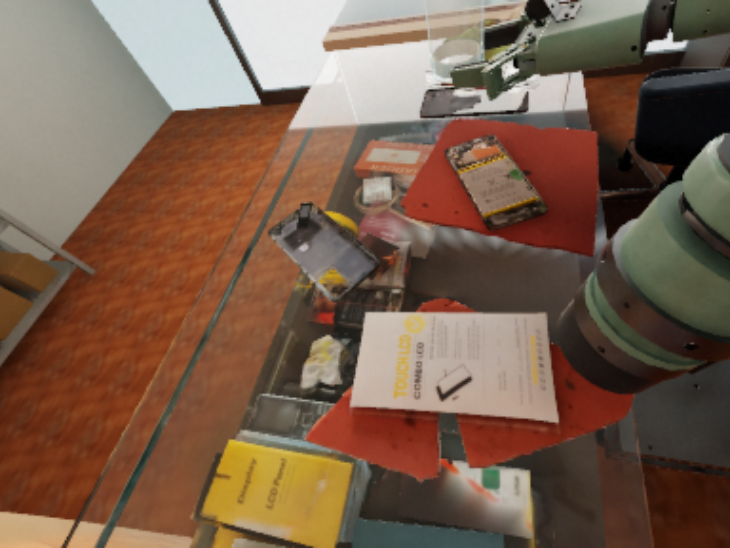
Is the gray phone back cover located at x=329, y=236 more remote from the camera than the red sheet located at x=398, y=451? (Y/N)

Y

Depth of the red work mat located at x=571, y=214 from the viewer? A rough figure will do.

about 40 cm

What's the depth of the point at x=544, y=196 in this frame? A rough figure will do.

about 42 cm

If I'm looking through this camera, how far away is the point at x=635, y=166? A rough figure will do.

about 166 cm

